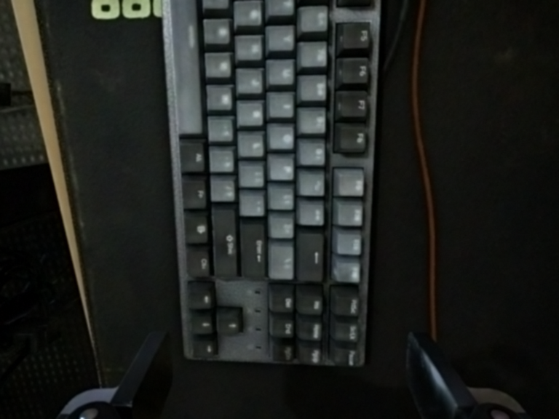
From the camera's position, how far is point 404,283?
11.35 inches

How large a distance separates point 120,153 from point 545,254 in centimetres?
31.8

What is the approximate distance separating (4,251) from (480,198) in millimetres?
572

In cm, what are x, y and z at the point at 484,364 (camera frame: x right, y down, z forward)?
(16.3, 12.4, 30.3)

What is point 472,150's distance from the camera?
0.266 meters

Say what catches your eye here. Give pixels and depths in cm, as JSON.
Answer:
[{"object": "keyboard cable", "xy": [381, 75], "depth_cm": 25.2}, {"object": "reddish-brown cable", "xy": [431, 244], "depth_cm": 27.8}]

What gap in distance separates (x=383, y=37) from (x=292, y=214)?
131 mm

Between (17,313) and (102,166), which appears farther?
(17,313)

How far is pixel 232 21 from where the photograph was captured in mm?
230

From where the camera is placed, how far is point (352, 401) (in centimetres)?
31.2

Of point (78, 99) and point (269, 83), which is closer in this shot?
point (269, 83)

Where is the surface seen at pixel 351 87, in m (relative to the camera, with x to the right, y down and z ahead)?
(0.043, -0.073, 0.230)

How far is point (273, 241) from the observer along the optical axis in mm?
255

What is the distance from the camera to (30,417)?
122.2cm

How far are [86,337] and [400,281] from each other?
1.157m

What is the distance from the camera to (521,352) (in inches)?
11.83

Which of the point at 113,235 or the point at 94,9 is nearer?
the point at 94,9

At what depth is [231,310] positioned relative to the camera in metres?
0.269
